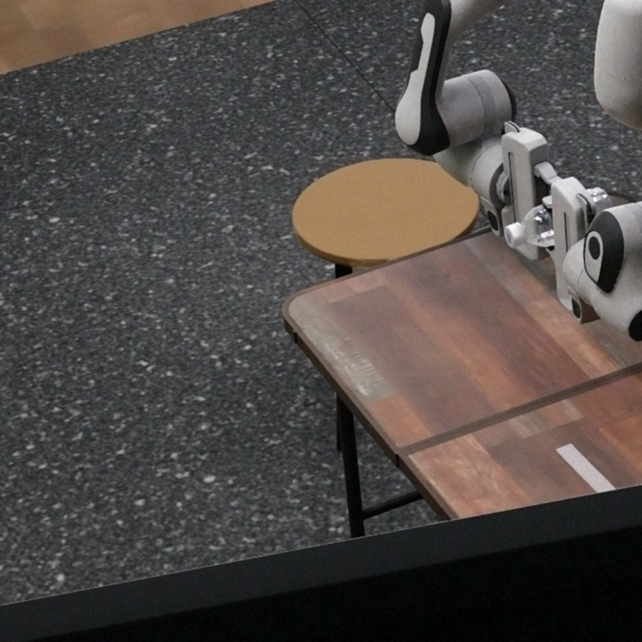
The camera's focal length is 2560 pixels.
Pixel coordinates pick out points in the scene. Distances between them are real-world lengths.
Operator: Could you work out the distance between the point at 55,274 and the point at 205,214?
Robot: about 0.35m
Operator: distance camera the point at 471,138
Robot: about 3.77m
Operator: Who's farther from the camera here, the point at 435,46 or the point at 304,262?
Robot: the point at 304,262
Operator: Is the point at 205,214 or the point at 467,168 the nearer one?
Robot: the point at 467,168
Operator: is the point at 46,537 behind the point at 55,274 depth-wise
Robot: no
